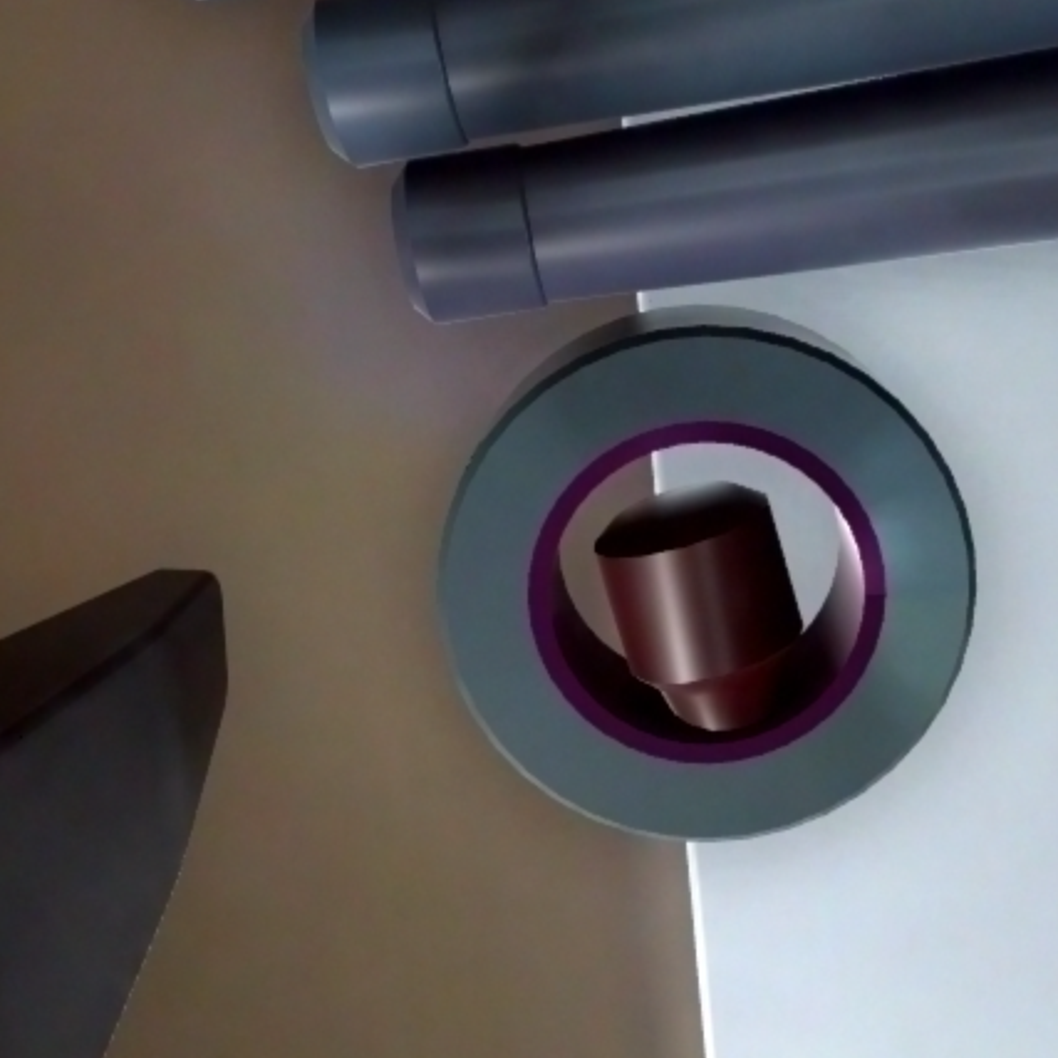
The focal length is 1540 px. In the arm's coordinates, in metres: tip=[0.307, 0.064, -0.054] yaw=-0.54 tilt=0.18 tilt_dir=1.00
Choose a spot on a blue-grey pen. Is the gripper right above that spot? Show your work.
Blue-grey pen: pixel (504, 43)
Going straight down, the gripper lands at: (698, 596)
Error right in the image: about -0.017 m
Error up in the image: about 0.042 m
Image right, in the arm's axes = (cos(yaw), sin(yaw)) = (cos(-0.54), sin(-0.54)) = (0.858, -0.514)
Image up, in the arm's axes = (-sin(yaw), cos(yaw)) = (0.514, 0.858)
Move = error right * image right + error up * image up = -0.017 * (0.858, -0.514) + 0.042 * (0.514, 0.858) = (0.007, 0.045) m
Goal = tip + move = (0.307, 0.064) + (0.007, 0.045) = (0.314, 0.109) m
Length of the move = sqrt(0.007^2 + 0.045^2) = 0.046 m
Lined up (within 0.02 m)? 0.046 >= 0.02, so no
